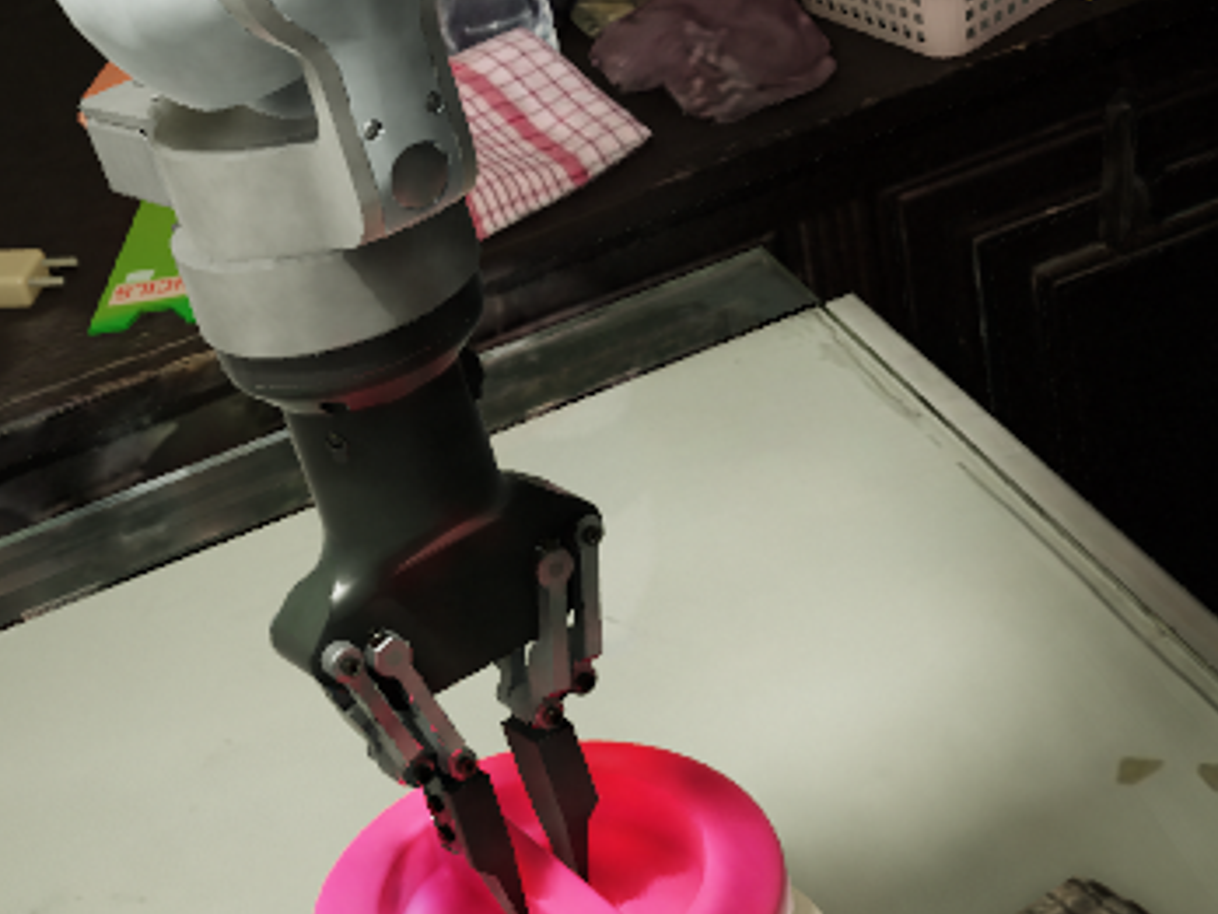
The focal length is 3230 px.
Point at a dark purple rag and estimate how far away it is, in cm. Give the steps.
Position in the image: (694, 47)
Edge pixels: (630, 94), (801, 8)
Span in the image = sqrt((801 - 630)^2 + (94 - 8)^2) = 191 px
True span ≈ 10.4 cm
Distance from the camera = focal length * true span / span in the image = 3230 * 10.4 / 191 = 175.9 cm
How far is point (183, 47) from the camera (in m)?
0.75
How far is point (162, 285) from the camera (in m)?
1.66
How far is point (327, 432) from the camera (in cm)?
82.1
